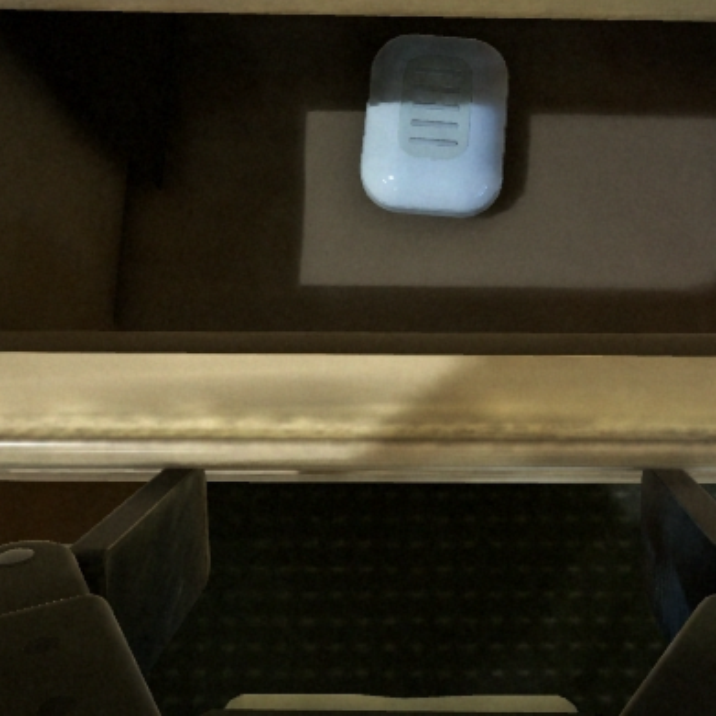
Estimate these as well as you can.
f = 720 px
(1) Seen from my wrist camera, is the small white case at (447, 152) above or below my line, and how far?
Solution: Shift 7.7 cm up to line up.
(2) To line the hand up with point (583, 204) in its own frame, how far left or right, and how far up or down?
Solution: Move the gripper 5.0 cm right and 6.3 cm up.
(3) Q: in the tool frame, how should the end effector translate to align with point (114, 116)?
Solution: Slide 9.0 cm left and 8.6 cm up.
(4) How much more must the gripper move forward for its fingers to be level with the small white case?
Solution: Looks like 9.5 cm.
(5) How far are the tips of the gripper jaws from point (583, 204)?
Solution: 14.0 cm in a straight line.
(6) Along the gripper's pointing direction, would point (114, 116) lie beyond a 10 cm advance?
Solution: No
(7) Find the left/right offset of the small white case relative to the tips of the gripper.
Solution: 0.5 cm right, more or less.
